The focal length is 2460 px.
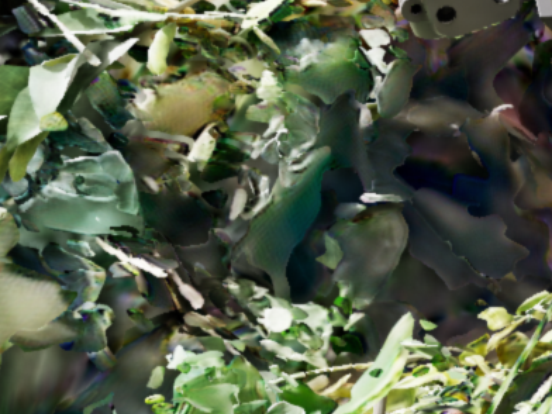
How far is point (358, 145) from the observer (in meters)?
1.166

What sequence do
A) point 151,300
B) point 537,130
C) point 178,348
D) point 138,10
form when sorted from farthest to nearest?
point 537,130, point 138,10, point 151,300, point 178,348

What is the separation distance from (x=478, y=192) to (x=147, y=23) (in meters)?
0.183

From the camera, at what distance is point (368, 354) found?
1.136 metres

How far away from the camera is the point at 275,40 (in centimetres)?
118.7

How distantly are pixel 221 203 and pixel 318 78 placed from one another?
0.247 ft

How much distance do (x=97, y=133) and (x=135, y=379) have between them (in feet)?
0.435

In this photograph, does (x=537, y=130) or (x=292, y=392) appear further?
(x=537, y=130)

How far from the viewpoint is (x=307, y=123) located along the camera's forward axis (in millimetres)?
1166

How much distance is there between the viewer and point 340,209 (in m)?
1.157

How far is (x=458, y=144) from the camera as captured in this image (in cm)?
123.3

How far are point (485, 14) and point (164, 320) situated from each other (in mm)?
409

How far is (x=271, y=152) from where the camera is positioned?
115.4 centimetres

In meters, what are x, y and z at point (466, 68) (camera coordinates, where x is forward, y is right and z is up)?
(1.240, 0.096, 0.070)

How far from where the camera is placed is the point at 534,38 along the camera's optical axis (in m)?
1.238

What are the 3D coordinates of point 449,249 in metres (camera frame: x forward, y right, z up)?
(1.180, 0.083, -0.021)

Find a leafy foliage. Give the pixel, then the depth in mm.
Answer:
(6, 104), 1157 mm

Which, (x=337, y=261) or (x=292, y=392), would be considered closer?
(x=292, y=392)
